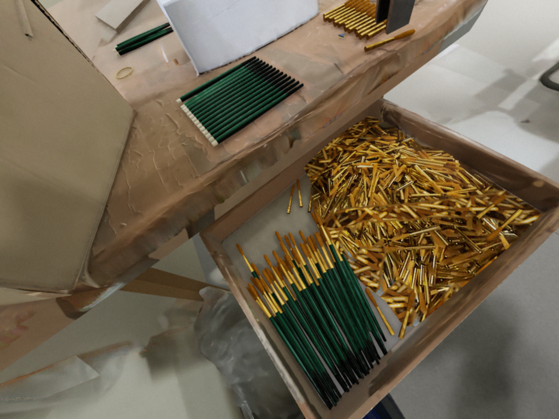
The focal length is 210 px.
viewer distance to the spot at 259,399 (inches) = 26
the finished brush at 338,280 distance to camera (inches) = 13
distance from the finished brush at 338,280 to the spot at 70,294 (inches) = 12
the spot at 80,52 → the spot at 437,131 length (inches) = 20
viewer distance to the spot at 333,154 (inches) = 16
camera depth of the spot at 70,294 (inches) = 8
